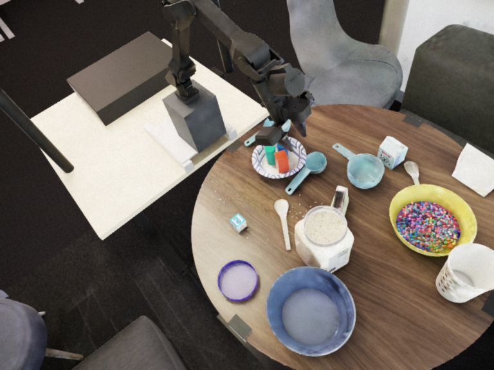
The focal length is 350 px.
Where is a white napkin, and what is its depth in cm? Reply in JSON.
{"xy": [482, 173], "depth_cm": 87.4}
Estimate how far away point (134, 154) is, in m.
1.45
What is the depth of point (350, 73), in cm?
208.8
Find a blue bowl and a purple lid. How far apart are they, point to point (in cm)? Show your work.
Blue bowl: at (308, 309), depth ≈ 75.4 cm
Purple lid: at (232, 284), depth ≈ 81.3 cm
Gap across the image ≈ 17.1 cm
Depth gap = 81.3 - 75.4 = 5.9 cm
Total distance = sqrt(gap across the image^2 + depth gap^2) = sqrt(17.1^2 + 5.9^2) = 18.1 cm
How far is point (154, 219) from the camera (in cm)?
225.9
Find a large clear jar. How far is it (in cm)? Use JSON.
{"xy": [324, 245], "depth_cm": 68.2}
